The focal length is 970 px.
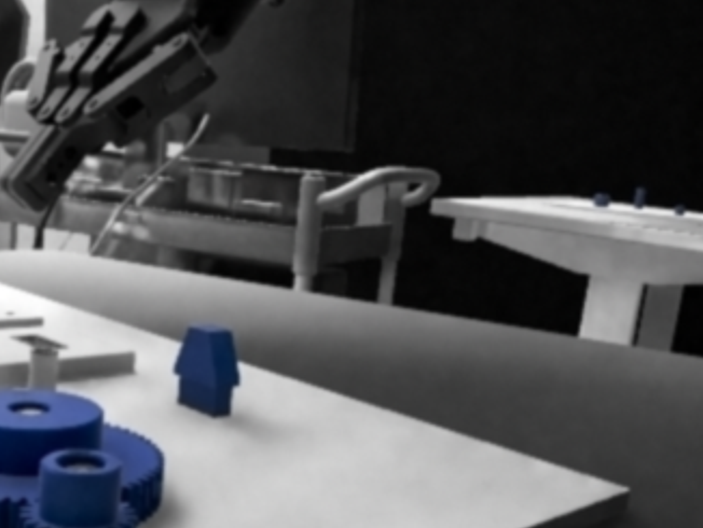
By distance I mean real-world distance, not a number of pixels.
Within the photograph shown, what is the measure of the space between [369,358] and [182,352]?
15.7 centimetres

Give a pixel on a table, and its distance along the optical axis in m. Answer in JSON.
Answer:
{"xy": [546, 233], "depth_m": 1.599}

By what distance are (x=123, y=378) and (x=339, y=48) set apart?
4.155ft

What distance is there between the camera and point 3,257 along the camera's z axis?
0.652 meters

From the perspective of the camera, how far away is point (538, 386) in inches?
16.77

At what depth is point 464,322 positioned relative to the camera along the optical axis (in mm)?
583

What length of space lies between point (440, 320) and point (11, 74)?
4.770ft

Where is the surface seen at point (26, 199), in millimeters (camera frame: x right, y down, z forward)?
(-151, -30, 443)

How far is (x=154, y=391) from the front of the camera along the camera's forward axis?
0.318m

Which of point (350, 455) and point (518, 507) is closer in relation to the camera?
point (518, 507)

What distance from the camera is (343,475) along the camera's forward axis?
0.255 metres

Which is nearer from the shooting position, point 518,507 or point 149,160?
point 518,507

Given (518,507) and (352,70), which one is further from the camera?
(352,70)

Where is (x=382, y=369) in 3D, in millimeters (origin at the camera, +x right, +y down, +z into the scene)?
(13, 46, 425)

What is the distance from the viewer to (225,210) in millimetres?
1519

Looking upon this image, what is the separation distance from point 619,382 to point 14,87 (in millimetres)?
1605

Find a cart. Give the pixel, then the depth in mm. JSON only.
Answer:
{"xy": [309, 251], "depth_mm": 1346}

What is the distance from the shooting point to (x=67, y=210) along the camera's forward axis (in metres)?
1.509

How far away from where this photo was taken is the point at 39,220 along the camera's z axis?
5.025ft
